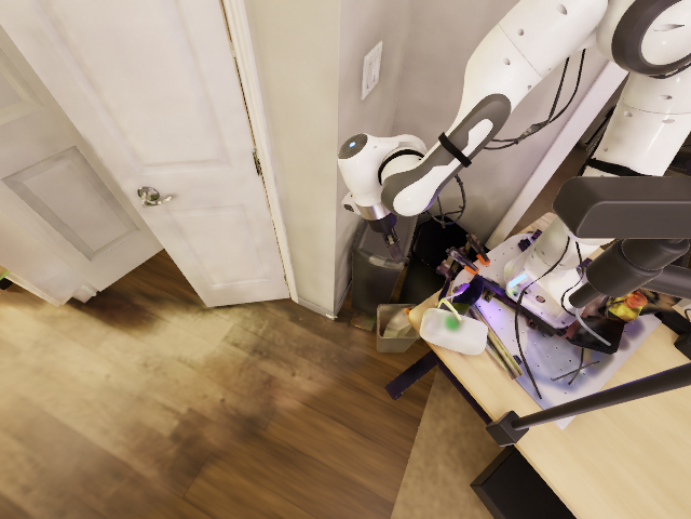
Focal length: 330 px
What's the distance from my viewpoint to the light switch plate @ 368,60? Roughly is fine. Relative to the camera, the light switch plate @ 368,60 sits at a depth of 0.86m.
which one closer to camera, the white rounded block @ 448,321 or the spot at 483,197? Weighing the white rounded block @ 448,321 against the spot at 483,197 for camera distance, the nearer is the white rounded block @ 448,321.
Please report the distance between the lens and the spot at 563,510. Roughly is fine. The spot at 563,510 appears at a camera distance of 1.22m.
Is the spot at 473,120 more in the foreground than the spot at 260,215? Yep
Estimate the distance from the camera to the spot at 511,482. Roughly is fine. In camera coordinates, the spot at 511,482 has a depth of 1.26m.
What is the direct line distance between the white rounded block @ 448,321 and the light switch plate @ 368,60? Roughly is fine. The distance from the white rounded block @ 448,321 to the light switch plate @ 368,60 is 0.71m.
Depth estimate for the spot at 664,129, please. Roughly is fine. The spot at 664,129 is at a depth of 0.50m.
